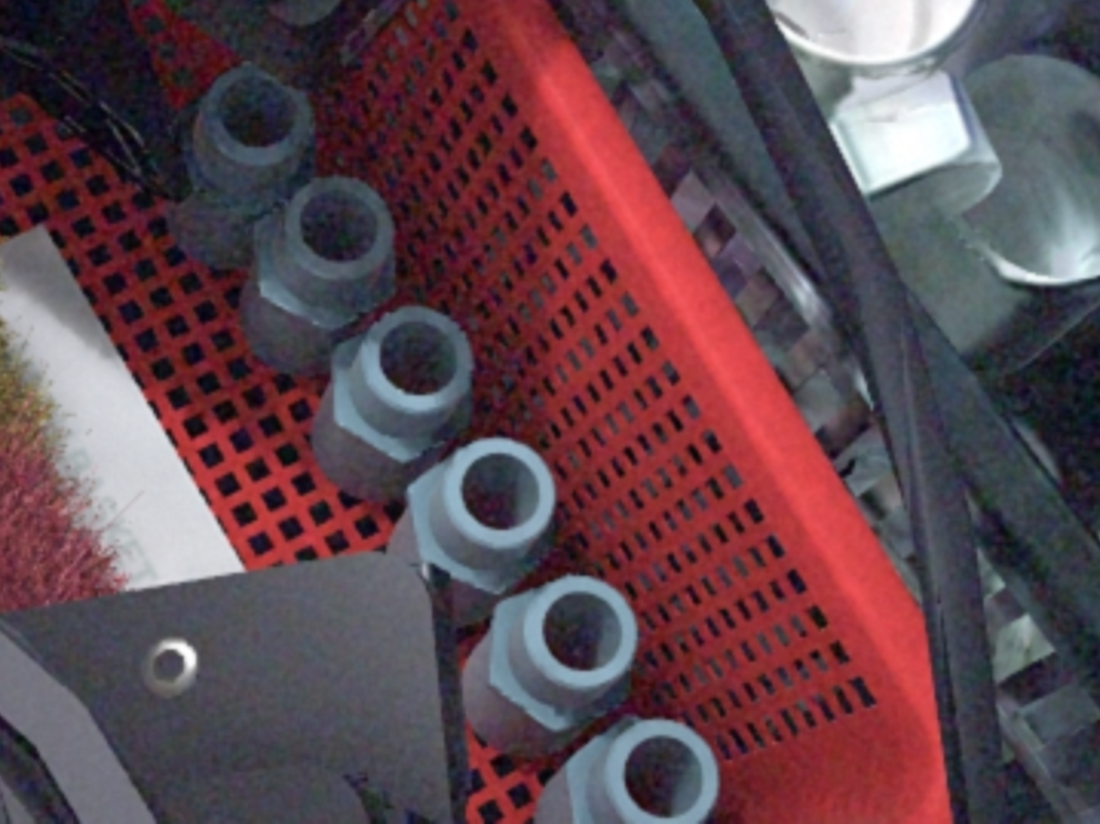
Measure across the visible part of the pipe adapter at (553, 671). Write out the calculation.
Actual span ~ 3.3 cm
Edge pixels: (504, 601), (591, 723)
Span in the image = sqrt((591 - 504)**2 + (723 - 601)**2) = 150 px
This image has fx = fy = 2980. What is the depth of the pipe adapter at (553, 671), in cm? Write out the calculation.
Distance from the camera = focal length * actual span / span in the image = 2980 * 3.3 / 150 = 65.6 cm
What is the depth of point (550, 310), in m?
0.65
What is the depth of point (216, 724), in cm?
25.7
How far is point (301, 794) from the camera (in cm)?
23.2
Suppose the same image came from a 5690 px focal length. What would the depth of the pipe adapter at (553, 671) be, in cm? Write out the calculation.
Distance from the camera = focal length * actual span / span in the image = 5690 * 3.3 / 150 = 125.2 cm
